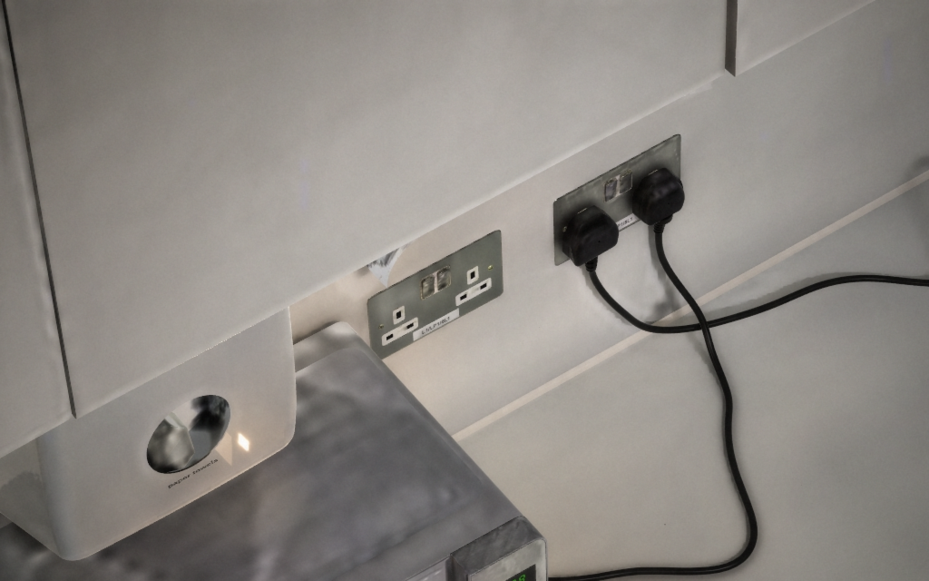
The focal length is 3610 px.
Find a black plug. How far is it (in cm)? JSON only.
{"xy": [666, 201], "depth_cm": 332.8}
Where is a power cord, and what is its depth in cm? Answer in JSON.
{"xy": [728, 441], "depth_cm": 337.7}
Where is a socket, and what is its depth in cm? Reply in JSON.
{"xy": [649, 163], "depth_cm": 331.4}
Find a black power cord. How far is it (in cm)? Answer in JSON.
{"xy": [857, 277], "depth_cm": 350.6}
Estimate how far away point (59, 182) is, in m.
2.422
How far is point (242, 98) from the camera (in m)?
2.482
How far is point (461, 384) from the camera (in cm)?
335.3
